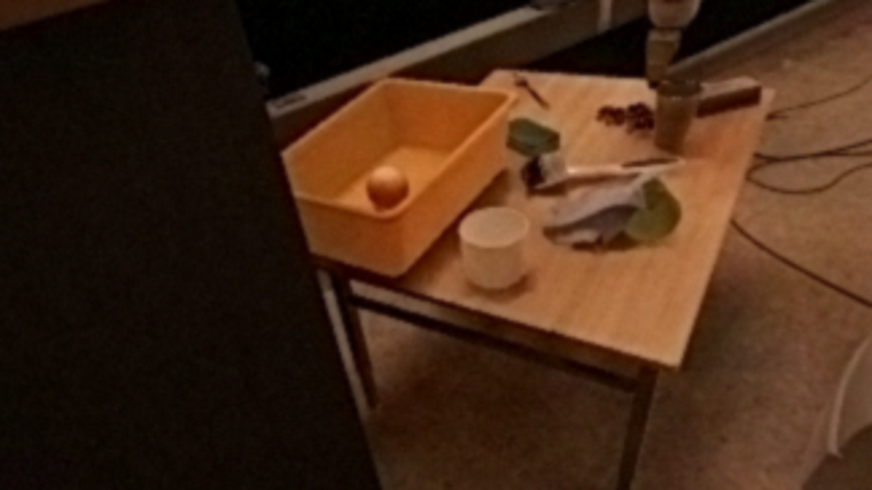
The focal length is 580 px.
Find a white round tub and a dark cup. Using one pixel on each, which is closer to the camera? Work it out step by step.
White round tub: pixel (485, 235), depth: about 86.4 cm
Dark cup: pixel (679, 114), depth: about 97.3 cm
Depths: 86.4 < 97.3
Answer: white round tub
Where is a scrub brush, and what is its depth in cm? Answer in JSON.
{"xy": [542, 168], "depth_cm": 97.3}
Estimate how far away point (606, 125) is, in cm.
112.2
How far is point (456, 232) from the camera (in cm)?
94.2
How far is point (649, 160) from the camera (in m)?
0.98
